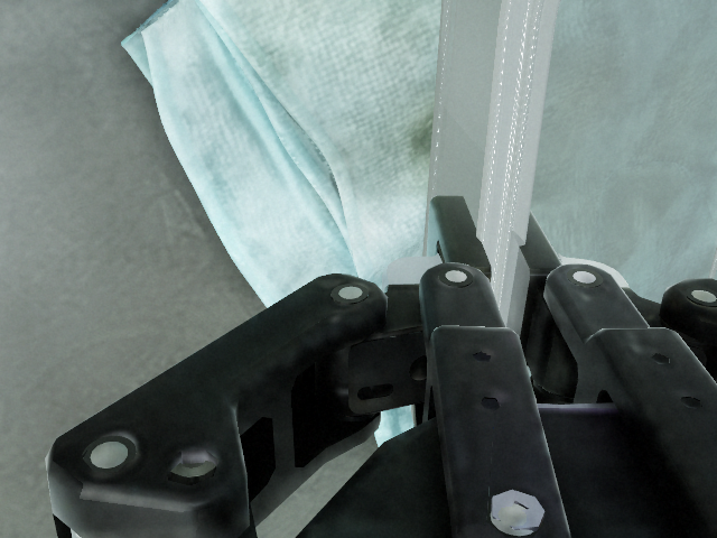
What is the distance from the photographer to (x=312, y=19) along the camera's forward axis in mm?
184

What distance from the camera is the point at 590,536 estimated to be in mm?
79

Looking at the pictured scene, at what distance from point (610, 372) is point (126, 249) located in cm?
15.5

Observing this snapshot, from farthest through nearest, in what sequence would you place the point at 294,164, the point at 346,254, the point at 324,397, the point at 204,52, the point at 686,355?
the point at 346,254
the point at 294,164
the point at 204,52
the point at 324,397
the point at 686,355

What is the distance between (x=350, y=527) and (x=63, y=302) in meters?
0.162

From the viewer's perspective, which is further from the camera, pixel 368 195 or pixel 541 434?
pixel 368 195

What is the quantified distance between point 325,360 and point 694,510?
2.40 inches

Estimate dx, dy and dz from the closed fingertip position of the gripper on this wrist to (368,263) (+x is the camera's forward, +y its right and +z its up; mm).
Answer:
(45, -23, -7)

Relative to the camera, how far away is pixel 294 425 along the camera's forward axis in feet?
0.412

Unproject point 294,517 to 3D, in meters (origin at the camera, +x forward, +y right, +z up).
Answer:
(0.281, -0.024, -0.093)

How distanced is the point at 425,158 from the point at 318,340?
0.380 ft

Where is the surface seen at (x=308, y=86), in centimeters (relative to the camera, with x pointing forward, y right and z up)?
(19.0, -1.3, 4.6)

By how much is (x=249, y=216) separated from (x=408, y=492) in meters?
0.137

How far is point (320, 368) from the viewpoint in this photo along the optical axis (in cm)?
12.4

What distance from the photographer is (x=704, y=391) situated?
0.302ft

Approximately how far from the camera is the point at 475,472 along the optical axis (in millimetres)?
79

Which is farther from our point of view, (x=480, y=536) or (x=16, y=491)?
(x=16, y=491)

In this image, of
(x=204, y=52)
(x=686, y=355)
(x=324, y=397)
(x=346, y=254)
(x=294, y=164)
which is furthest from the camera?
(x=346, y=254)

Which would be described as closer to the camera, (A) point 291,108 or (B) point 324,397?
(B) point 324,397

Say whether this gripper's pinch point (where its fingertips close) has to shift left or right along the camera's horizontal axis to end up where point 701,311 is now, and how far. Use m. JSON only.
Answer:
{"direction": "right", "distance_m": 0.028}

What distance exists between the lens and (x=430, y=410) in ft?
0.346

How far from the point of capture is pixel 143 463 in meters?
0.084

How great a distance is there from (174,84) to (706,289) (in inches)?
5.11

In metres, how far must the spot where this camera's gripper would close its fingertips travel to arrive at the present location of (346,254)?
0.066

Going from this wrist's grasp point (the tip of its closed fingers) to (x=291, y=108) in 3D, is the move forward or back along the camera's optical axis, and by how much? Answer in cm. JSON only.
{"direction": "forward", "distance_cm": 2.0}

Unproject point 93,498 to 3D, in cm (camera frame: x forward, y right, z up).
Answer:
(8.1, -2.9, -2.5)

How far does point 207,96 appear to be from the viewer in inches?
7.46
